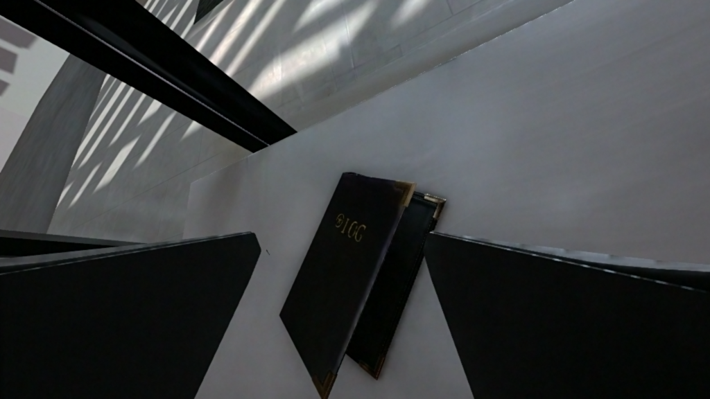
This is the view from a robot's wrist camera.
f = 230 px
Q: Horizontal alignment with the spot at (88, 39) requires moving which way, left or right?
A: left
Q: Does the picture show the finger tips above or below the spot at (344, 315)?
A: above
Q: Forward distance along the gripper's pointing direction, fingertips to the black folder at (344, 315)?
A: about 45 millimeters
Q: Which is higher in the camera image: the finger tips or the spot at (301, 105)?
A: the spot at (301, 105)
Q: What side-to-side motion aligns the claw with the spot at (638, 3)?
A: right: 319 millimeters
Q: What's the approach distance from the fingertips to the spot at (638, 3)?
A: about 270 millimeters
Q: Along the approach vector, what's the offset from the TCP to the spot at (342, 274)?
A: about 85 millimeters
